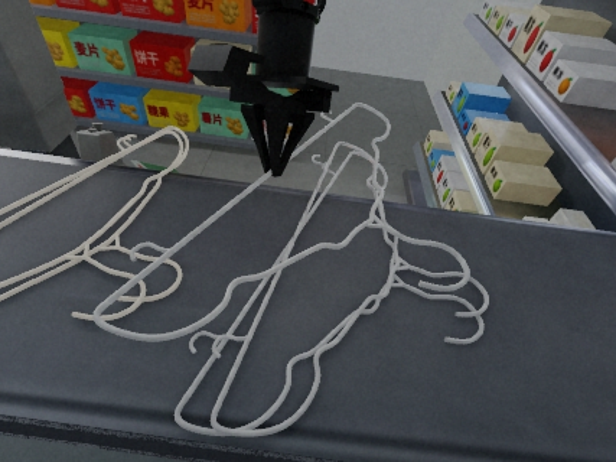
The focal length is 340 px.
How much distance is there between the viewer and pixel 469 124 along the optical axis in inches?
61.23

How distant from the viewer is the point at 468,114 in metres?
1.595

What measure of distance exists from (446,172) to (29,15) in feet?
5.555

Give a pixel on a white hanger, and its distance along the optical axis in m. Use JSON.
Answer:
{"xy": [188, 329], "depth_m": 0.240}

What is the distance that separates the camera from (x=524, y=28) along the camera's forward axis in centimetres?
124.0

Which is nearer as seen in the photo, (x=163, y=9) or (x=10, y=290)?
(x=10, y=290)

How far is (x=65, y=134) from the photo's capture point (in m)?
0.996

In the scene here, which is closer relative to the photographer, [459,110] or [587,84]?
[587,84]

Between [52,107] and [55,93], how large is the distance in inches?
1.61

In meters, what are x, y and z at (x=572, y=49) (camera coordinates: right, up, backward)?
(0.789, 0.543, -1.043)

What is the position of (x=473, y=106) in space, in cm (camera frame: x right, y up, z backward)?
(78.8, 59.5, -164.2)

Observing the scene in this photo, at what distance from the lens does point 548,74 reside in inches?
43.18

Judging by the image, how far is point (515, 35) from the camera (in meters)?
1.288

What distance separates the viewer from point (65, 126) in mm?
992

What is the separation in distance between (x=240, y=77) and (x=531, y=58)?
4.251 ft

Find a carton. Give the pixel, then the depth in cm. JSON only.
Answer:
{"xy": [577, 88], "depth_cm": 97.9}

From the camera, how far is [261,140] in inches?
14.04

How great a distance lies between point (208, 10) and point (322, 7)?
1795 mm

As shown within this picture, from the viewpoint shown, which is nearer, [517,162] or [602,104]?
[602,104]
